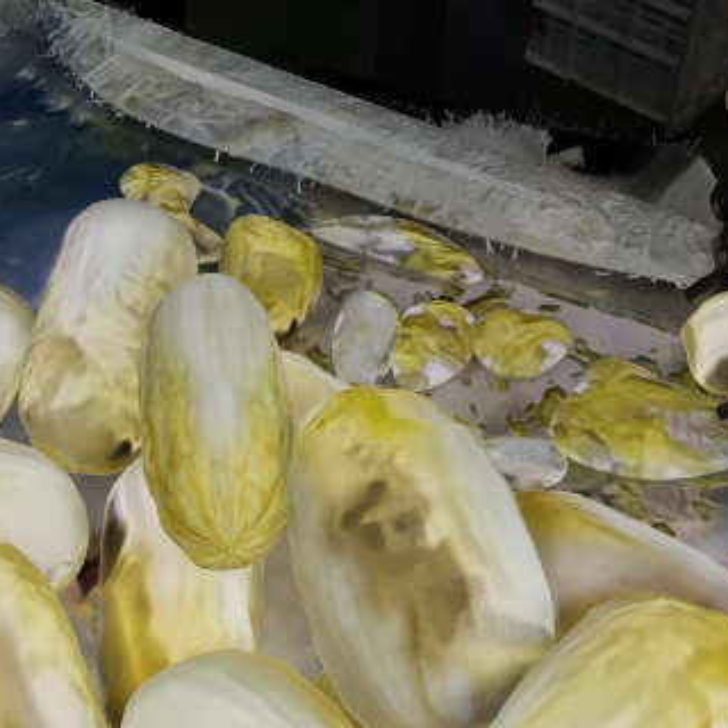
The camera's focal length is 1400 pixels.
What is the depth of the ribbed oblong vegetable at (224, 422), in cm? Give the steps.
Actual size ≈ 6.0 cm
Opposite edges: (141, 422), (293, 422)
Size in the image = 293 - 141 = 152 px
Distance = focal length · actual size / size in the image = 1400 · 6.0 / 152 = 55.3 cm
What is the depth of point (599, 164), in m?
1.132
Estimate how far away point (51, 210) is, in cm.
79.5
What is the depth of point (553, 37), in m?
2.211
